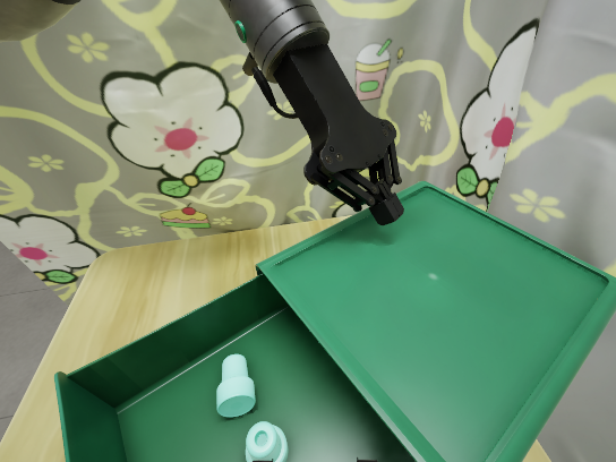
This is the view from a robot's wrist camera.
The camera is separated from the mint green stepped cylinder at x=240, y=399 by 19.9cm.
The 3D distance between the mint green stepped cylinder at x=240, y=399 and the spot at x=180, y=298 comes to 33.3cm.
Measured in 3D, the distance from the spot at x=216, y=267 to the spot at x=301, y=314 is 38.4cm.
The spot at x=486, y=250 and the spot at x=39, y=322 sit about 177.9cm from each other.
